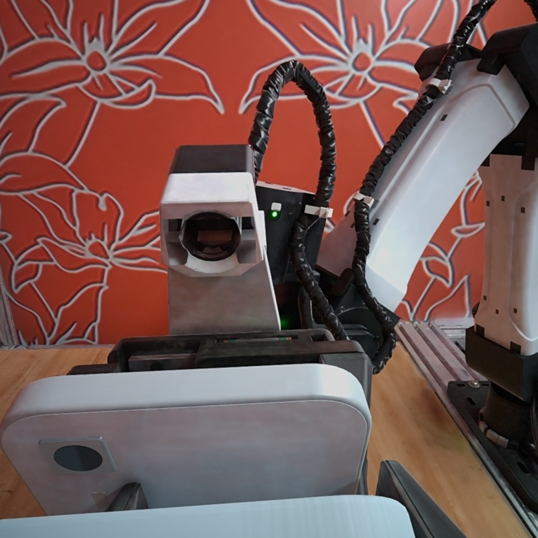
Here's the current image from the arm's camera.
the surface at column 196, row 252 left-right relation to gripper: left
sideways offset of the surface at column 322, row 308 from fingertips: 0.042 meters to the right
jaw tips to the surface at column 196, row 252 forward along the approach axis: 0.072 meters
gripper lateral delta to the surface at column 196, row 301: 0.024 meters to the left
camera depth of the surface at column 196, row 301: 0.172 meters
